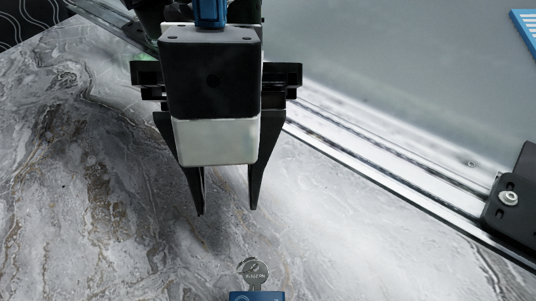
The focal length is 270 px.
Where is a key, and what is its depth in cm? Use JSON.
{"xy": [260, 276], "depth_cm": 19.0}
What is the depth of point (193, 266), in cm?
26.0
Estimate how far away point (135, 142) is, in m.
0.35
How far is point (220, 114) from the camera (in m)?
0.09
